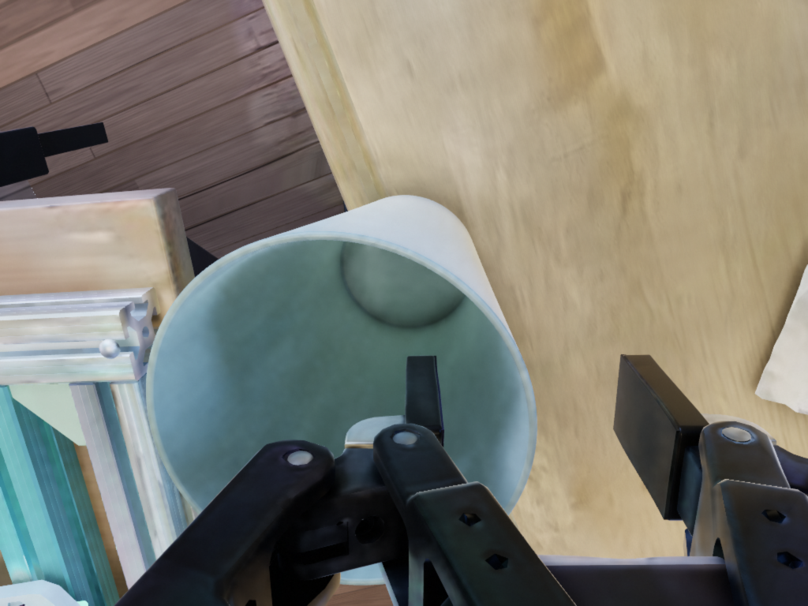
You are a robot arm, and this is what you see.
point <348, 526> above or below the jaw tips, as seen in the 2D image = Below
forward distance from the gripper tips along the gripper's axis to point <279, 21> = 4.7 inches
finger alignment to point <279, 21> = Left by 3.0 inches / up by 3.6 inches
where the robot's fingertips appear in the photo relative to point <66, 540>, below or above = Above
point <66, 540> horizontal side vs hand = Left
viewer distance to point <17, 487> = 14.7 inches
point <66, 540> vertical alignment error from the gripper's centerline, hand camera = Down by 7.2 inches
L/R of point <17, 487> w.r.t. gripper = Left
